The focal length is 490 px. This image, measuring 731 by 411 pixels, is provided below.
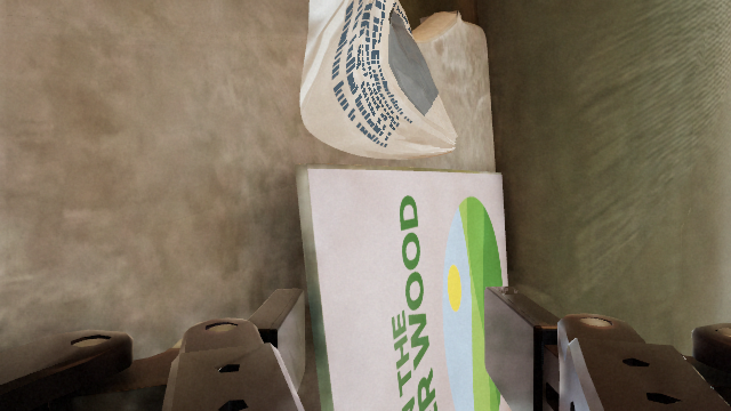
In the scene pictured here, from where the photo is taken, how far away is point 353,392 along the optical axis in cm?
13.0

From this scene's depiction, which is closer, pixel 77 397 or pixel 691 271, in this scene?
pixel 77 397

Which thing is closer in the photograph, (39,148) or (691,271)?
(39,148)

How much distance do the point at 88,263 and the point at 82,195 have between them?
0.043ft

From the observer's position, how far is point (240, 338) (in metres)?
0.073

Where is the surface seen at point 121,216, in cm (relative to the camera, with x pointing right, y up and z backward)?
(-5.0, -0.2, -10.2)

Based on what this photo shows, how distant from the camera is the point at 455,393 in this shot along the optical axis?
202mm

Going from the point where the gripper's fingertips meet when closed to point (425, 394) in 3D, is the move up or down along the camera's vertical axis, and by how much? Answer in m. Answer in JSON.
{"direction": "down", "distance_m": 0.035}

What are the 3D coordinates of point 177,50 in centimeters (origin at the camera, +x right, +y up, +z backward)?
(-4.3, 3.6, -11.3)

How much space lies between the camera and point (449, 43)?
25.5cm

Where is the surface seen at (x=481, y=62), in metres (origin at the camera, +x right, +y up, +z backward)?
(0.071, 0.087, -0.300)

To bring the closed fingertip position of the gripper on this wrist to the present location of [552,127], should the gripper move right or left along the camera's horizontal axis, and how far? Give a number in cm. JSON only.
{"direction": "right", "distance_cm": 10.7}

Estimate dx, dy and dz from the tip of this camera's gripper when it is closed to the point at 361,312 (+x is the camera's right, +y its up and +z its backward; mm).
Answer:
(-8, 1, -12)

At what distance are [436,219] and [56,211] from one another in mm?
143

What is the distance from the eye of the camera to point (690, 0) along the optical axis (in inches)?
10.86

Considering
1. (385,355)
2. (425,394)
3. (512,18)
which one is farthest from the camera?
(512,18)

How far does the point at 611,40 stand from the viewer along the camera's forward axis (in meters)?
0.281

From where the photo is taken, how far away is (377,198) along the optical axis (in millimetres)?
155

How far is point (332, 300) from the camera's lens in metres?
0.126

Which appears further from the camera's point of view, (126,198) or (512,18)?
(512,18)

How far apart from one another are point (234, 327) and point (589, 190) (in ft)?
0.898

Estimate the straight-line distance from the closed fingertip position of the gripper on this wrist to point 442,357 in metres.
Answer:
0.076

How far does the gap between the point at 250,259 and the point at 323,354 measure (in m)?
0.033

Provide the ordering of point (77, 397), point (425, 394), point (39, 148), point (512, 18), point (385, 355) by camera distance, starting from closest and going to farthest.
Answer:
point (77, 397)
point (39, 148)
point (385, 355)
point (425, 394)
point (512, 18)

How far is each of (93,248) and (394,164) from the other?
129 millimetres

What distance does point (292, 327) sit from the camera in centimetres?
10.3

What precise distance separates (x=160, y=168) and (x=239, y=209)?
26 millimetres
